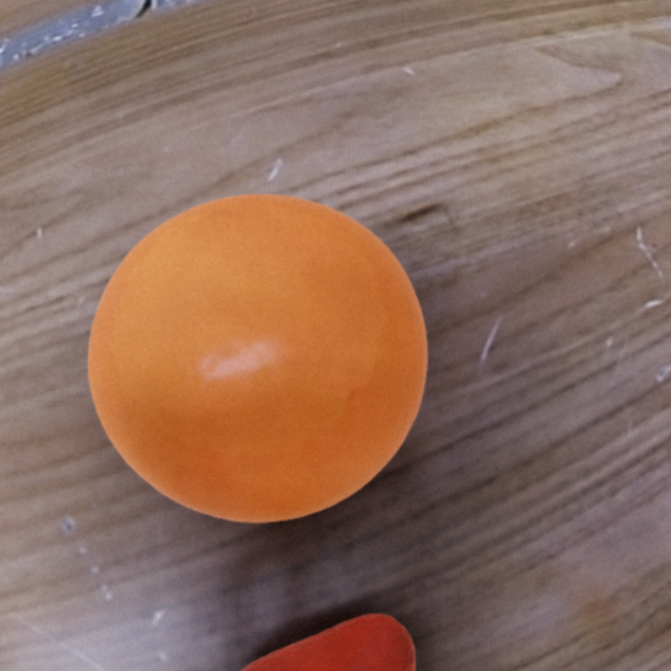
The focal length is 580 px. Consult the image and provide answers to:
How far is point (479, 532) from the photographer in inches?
6.28

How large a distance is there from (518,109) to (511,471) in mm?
130

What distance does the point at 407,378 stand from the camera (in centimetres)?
11.2

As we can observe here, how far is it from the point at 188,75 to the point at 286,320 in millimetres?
145

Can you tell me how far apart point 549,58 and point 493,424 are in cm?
15.0

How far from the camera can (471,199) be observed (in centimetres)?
18.8

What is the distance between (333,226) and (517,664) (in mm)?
136

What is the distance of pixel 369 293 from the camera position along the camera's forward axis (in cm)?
10.7

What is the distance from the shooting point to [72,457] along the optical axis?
0.520 ft

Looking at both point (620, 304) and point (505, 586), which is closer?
point (505, 586)

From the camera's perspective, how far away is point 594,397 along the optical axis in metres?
0.172

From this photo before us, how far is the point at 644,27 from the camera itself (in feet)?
0.720

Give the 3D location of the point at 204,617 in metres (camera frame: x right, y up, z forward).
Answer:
(-0.036, -0.080, 0.149)

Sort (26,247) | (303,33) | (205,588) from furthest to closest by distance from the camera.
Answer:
(303,33) → (26,247) → (205,588)

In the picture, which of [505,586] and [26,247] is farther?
[26,247]

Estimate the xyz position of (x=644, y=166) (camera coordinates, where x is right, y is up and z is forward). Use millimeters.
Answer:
(120, 63, 197)

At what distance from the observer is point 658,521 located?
0.531 ft

